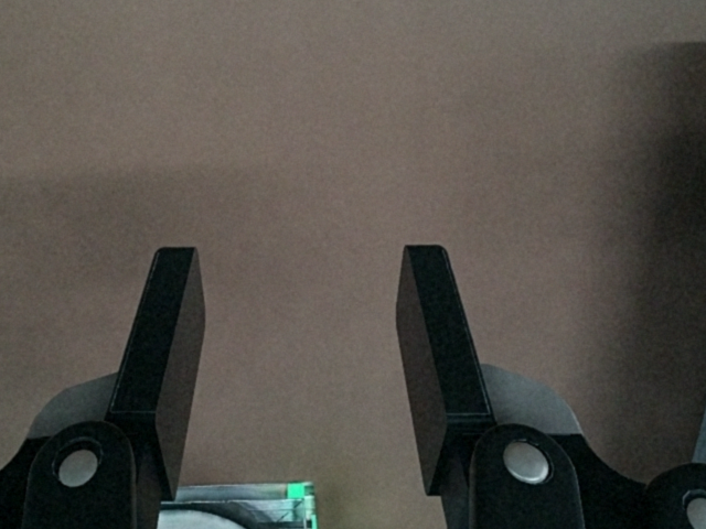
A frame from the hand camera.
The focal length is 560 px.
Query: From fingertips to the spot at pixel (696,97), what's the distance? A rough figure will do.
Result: 33 cm, roughly.
